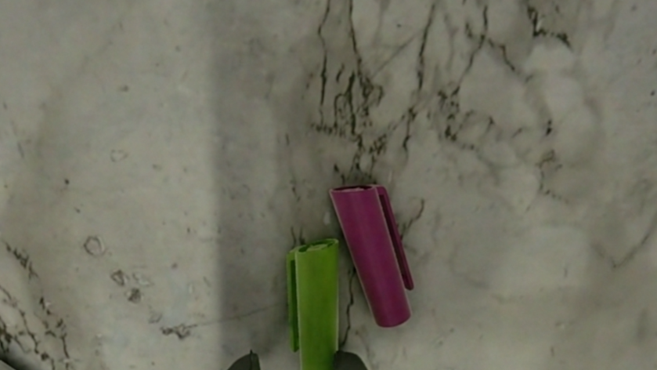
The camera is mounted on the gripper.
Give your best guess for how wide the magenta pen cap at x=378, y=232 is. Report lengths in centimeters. About 1.5 centimeters.
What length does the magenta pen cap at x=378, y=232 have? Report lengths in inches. About 1.6 inches.
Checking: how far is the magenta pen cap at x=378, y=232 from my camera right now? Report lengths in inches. About 5.2 inches.
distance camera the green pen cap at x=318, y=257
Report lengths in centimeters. About 13.2 centimeters.
